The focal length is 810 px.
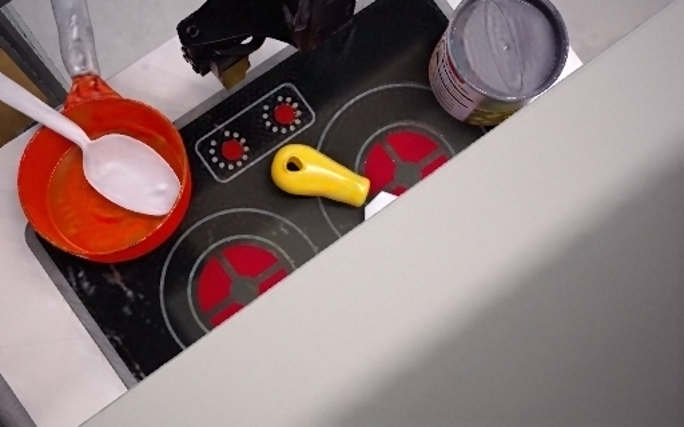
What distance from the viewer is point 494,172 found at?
0.584 feet

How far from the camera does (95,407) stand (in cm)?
43.7

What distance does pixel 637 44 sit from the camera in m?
0.186

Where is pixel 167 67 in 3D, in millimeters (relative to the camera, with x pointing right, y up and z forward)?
(-101, 84, 469)

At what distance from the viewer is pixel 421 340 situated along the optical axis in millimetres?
171

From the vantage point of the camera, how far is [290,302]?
170 mm

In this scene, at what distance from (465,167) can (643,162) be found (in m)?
0.041

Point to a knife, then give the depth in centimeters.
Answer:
[310,175], 44.1 centimeters

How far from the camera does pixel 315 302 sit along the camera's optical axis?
0.558ft

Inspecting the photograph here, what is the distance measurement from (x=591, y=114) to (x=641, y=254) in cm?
3.3

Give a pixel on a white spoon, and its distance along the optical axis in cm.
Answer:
(136, 180), 44.0 cm

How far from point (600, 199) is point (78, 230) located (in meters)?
0.325

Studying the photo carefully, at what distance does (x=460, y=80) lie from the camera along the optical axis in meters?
0.427

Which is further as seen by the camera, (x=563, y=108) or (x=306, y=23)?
(x=306, y=23)

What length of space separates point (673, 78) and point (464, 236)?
62 millimetres

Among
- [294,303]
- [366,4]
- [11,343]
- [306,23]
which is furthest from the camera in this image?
[366,4]

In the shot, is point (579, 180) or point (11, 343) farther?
point (11, 343)

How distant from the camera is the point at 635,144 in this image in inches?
7.17

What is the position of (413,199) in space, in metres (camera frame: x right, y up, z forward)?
(0.015, 0.003, 0.176)
